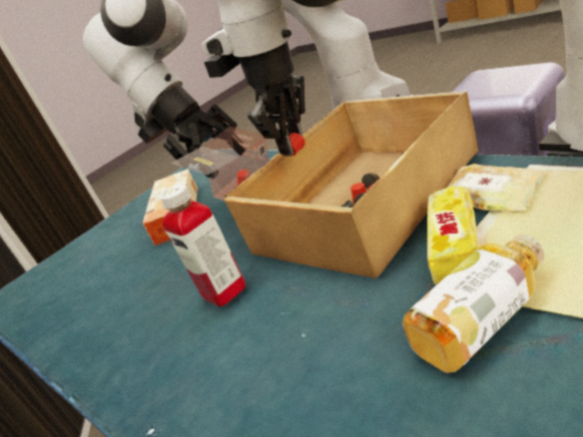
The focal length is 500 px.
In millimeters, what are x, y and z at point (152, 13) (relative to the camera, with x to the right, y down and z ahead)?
(-212, -312, 762)

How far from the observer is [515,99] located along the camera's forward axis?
0.959 meters

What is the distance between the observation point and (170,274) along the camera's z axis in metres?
0.883

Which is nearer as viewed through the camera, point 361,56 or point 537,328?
point 537,328

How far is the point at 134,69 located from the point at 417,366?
66.6cm

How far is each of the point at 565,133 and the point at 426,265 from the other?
0.348 m

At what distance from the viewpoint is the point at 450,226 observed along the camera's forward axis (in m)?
0.639

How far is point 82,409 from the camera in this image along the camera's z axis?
2.155ft

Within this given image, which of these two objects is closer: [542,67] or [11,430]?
[542,67]

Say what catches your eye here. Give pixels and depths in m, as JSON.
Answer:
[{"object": "snack bag", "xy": [524, 185], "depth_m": 0.717}, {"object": "red juice bottle", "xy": [179, 222], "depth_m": 0.679}, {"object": "amber drink bottle", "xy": [439, 337], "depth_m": 0.485}]

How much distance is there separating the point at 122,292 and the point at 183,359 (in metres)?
0.270

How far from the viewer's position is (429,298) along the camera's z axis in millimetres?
525

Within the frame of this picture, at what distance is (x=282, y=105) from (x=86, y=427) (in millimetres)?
1380

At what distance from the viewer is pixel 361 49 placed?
1030mm

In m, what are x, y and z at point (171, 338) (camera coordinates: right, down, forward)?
(-0.175, 0.175, 0.722)

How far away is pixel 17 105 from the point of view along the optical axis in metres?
1.789

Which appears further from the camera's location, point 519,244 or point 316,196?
point 316,196

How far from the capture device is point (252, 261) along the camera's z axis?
828mm
